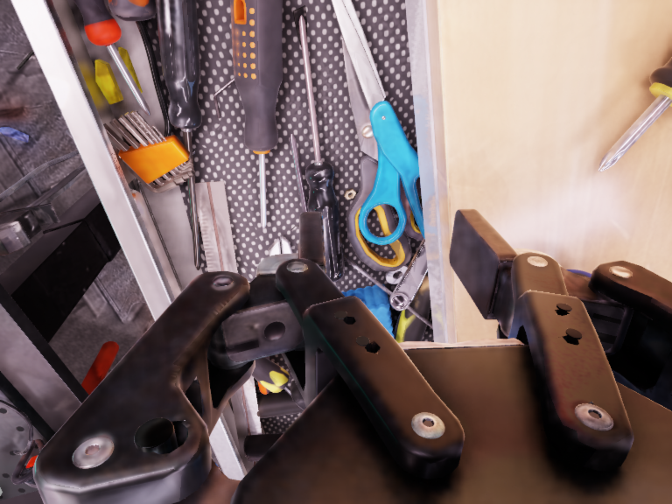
closer one? the metal ruler at (214, 256) / the black handled screwdriver at (176, 69)
It looks like the black handled screwdriver is nearer.

please estimate depth for the blue scissors at (388, 132)
The blue scissors at (388, 132) sits about 315 millimetres away.

In this picture, how far from the camera is the orange hex key holder at (172, 150)?
309 millimetres or so.

